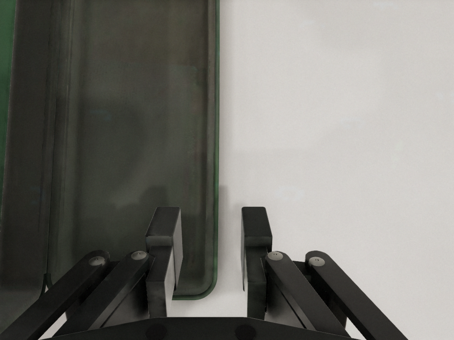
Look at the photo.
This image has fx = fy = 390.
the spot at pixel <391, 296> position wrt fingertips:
right: 75 mm; down: 46 mm; forward: 25 mm
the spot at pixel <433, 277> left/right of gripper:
right
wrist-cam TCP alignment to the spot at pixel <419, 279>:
right: 87 mm; down: 39 mm
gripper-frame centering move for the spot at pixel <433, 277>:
right: 93 mm; down: 39 mm
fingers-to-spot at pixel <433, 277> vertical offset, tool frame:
down: 39 mm
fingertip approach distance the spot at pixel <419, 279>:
28 mm
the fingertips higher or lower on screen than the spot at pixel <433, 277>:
higher
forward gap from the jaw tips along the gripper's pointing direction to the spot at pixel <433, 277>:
28 mm
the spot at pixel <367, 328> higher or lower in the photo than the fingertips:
lower
